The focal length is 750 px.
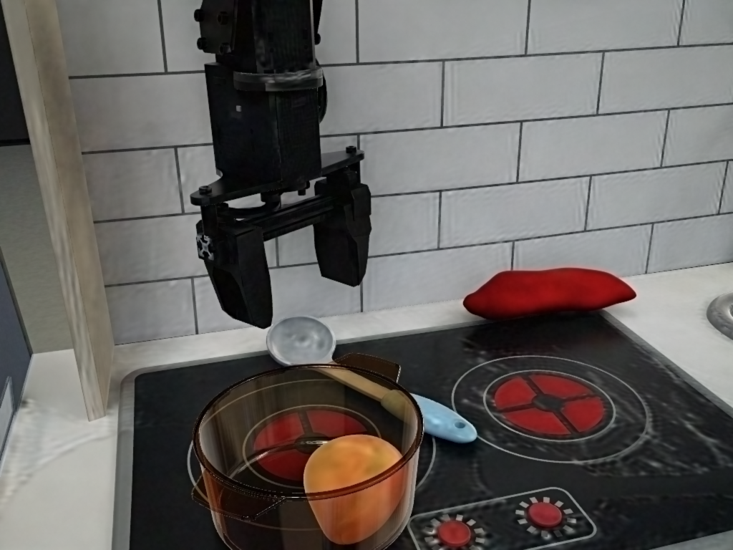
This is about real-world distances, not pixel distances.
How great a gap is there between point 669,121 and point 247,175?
0.277 m

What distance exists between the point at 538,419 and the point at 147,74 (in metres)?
0.254

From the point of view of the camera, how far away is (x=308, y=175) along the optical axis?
0.341 meters

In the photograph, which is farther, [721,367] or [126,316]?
[126,316]

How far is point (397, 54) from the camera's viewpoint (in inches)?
15.94

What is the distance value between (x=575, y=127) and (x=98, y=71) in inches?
10.61

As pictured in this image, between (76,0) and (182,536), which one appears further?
(76,0)

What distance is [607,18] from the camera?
42.9 cm

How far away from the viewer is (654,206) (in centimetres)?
48.7

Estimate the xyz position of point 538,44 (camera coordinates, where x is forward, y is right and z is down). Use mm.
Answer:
(424, 97, -130)

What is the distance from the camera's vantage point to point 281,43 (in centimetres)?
31.3

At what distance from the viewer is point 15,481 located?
0.316m

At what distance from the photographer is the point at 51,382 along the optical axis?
1.278ft

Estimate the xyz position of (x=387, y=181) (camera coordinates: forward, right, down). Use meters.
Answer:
(0.431, 0.012, -0.054)

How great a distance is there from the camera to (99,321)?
0.375 m

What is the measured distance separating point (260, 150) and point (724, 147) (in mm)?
318
